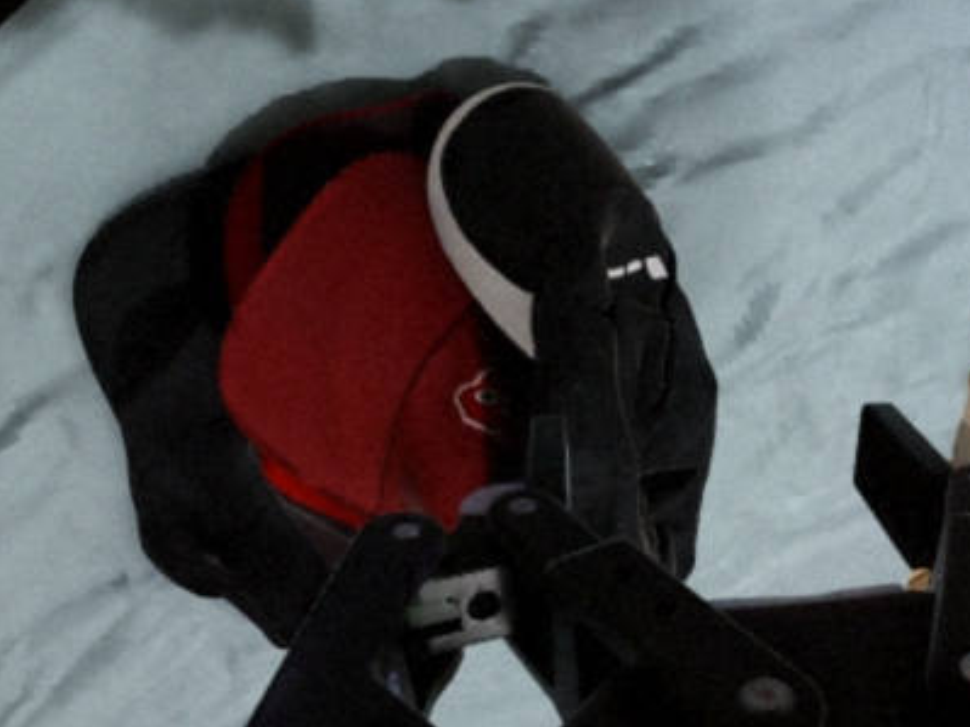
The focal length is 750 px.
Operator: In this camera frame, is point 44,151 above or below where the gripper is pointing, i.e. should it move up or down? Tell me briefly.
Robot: Up, in the camera frame.
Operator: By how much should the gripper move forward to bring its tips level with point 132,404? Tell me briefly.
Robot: Roughly 16.6 cm.
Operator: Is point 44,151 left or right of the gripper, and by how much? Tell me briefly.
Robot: For point 44,151: 26.2 cm to the left.
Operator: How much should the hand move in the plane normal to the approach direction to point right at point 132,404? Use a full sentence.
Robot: The gripper should go 25.9 cm to the left and 5.3 cm down.
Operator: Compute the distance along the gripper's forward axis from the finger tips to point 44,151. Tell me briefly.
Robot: 13.1 cm ahead.
